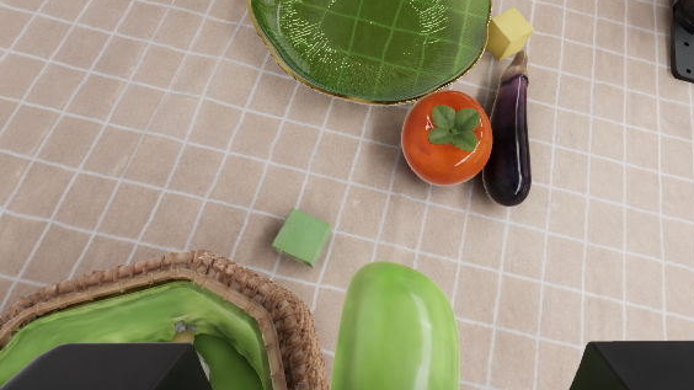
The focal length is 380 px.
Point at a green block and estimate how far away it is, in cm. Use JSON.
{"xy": [295, 233], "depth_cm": 30.0}
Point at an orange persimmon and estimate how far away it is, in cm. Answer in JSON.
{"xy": [454, 119], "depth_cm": 32.6}
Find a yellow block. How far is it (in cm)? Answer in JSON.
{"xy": [514, 32], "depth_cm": 39.4}
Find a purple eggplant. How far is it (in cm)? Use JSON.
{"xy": [512, 128], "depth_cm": 34.8}
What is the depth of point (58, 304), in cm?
18.2
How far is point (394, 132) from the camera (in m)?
0.38
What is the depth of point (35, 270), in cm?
30.0
